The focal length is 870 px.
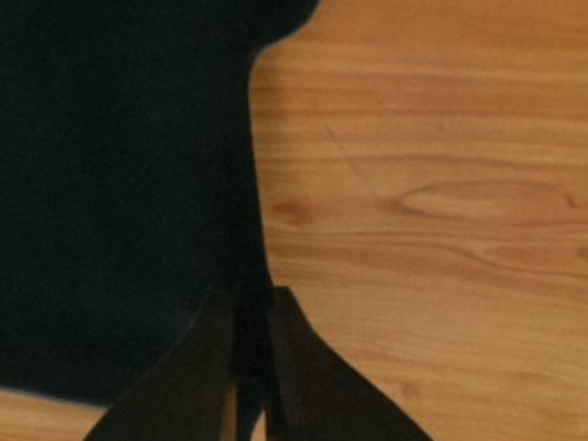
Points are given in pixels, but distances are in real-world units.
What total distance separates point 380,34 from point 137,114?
6.0 centimetres

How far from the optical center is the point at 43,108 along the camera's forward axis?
215mm

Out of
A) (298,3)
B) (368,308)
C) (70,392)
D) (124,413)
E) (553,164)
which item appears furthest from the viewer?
(70,392)

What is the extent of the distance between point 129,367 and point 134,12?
129 mm

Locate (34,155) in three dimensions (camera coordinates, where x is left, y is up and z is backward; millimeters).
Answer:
(68, 17, -224)

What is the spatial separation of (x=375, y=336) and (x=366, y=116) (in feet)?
0.272

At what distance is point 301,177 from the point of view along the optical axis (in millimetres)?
237

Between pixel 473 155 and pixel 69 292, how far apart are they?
0.411 feet

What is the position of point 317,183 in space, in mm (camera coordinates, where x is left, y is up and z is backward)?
(-6, 10, -237)

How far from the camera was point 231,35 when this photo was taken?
0.602ft

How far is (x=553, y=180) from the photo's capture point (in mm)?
229

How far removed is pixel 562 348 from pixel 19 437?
0.206m

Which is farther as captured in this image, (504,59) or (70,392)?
(70,392)

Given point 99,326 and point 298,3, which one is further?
point 99,326

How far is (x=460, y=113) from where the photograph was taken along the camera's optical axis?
8.60 inches

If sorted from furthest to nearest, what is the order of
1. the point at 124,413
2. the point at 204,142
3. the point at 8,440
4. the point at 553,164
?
the point at 8,440 > the point at 553,164 > the point at 204,142 > the point at 124,413

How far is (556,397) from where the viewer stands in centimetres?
28.5

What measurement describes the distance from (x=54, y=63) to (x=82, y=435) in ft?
0.573

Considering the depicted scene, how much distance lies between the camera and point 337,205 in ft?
0.793

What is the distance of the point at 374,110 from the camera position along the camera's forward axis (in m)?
0.220

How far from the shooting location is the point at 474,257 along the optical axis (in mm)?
249

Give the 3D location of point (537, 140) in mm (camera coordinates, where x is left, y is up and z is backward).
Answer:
(-61, 20, -222)

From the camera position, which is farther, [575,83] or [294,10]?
[575,83]
